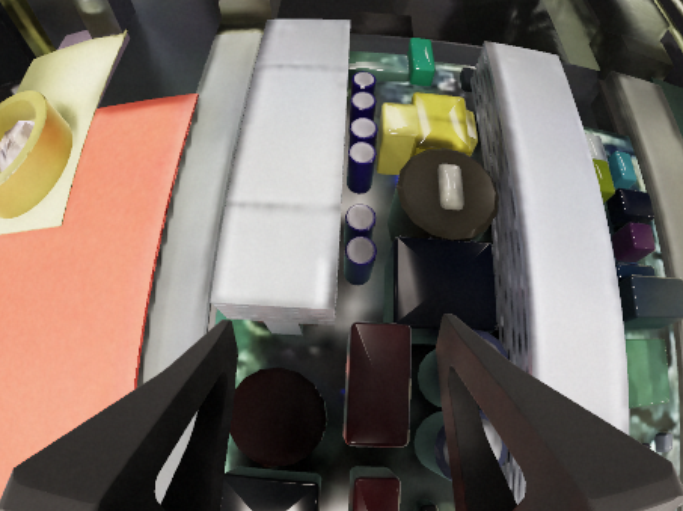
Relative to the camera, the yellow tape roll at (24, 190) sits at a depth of 24.8cm.
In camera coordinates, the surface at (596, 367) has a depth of 17.3cm.
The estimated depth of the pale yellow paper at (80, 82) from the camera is 31.3cm.
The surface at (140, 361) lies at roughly 23.2cm from the camera.
